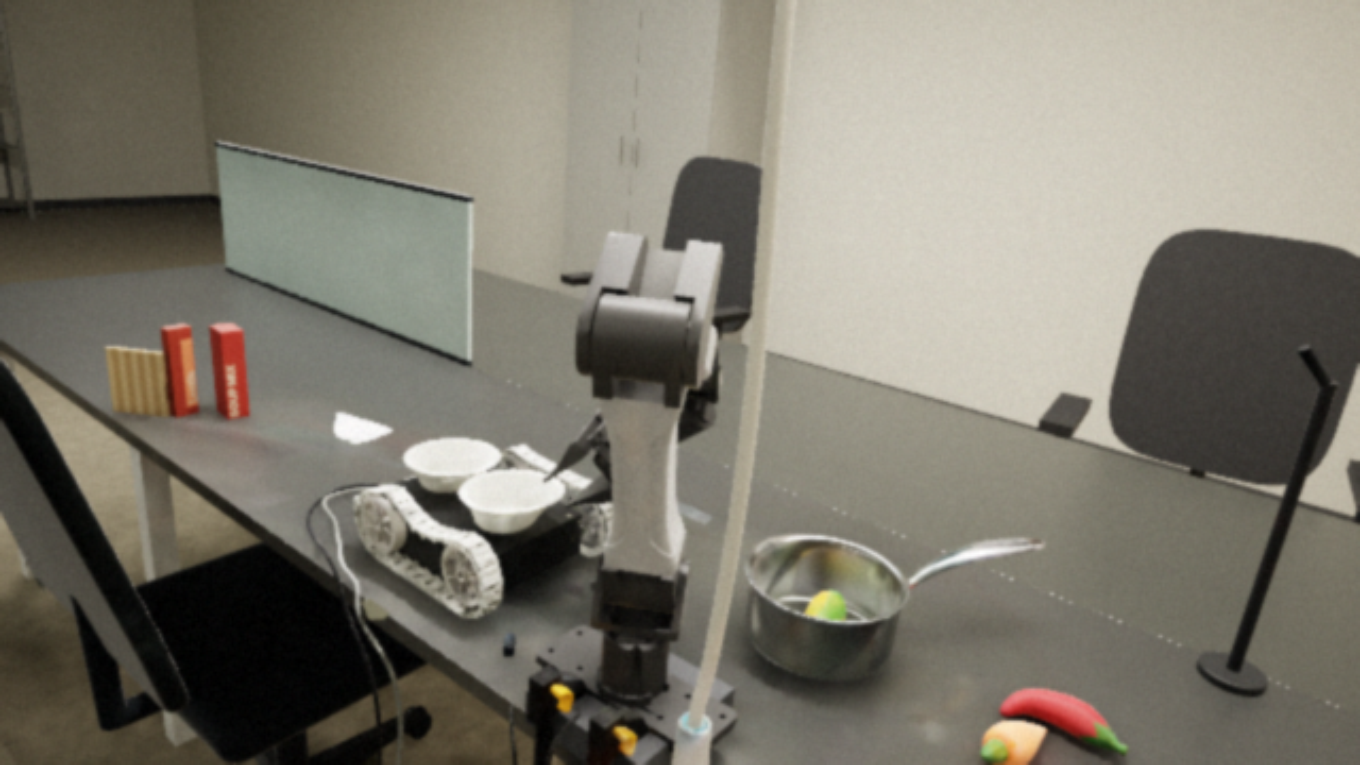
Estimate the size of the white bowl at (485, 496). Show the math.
True span ≈ 10.3 cm
Edges: (463, 501), (554, 501)
Span in pixels = 554 − 463 = 91 px
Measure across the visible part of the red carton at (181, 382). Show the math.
True span ≈ 15.4 cm
Edges: (175, 325), (185, 416)
Span in pixels = √((185 − 175)² + (416 − 325)²) = 92 px
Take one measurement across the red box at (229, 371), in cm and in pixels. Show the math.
True span ≈ 15.8 cm
Edges: (225, 323), (234, 418)
Span in pixels = √((234 − 225)² + (418 − 323)²) = 95 px
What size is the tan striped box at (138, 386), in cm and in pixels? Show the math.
True span ≈ 11.3 cm
Edges: (138, 348), (138, 414)
Span in pixels = 414 − 348 = 66 px
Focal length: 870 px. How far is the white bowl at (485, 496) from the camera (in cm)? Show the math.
Distance = focal length × true span ÷ span in pixels = 870 × 10.3 ÷ 91 = 98.5 cm
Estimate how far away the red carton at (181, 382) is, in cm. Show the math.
Distance = focal length × true span ÷ span in pixels = 870 × 15.4 ÷ 92 = 145.6 cm
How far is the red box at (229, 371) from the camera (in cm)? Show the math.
Distance = focal length × true span ÷ span in pixels = 870 × 15.8 ÷ 95 = 144.7 cm
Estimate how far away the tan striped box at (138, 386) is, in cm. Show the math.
Distance = focal length × true span ÷ span in pixels = 870 × 11.3 ÷ 66 = 149.0 cm
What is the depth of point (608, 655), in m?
0.790
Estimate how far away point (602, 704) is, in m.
0.799
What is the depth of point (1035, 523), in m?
1.316
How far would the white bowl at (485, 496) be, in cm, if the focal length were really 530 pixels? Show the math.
Distance = focal length × true span ÷ span in pixels = 530 × 10.3 ÷ 91 = 60.0 cm
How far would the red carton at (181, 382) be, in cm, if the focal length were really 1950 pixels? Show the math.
Distance = focal length × true span ÷ span in pixels = 1950 × 15.4 ÷ 92 = 326.4 cm
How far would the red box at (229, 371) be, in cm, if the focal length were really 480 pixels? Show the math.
Distance = focal length × true span ÷ span in pixels = 480 × 15.8 ÷ 95 = 79.8 cm
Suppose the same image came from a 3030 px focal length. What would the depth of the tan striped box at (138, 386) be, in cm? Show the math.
Distance = focal length × true span ÷ span in pixels = 3030 × 11.3 ÷ 66 = 518.8 cm
